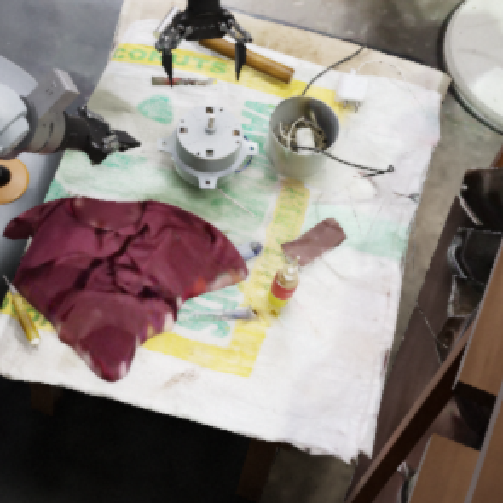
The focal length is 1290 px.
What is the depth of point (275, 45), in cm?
217.7
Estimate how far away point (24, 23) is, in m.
2.595
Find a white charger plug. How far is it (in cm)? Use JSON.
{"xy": [353, 92], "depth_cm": 208.8}
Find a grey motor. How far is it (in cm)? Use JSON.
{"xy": [220, 159], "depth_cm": 193.9}
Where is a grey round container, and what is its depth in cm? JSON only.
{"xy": [309, 108], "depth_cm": 202.7}
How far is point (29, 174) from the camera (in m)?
2.110
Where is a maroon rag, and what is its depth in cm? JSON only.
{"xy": [147, 263], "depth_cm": 187.3}
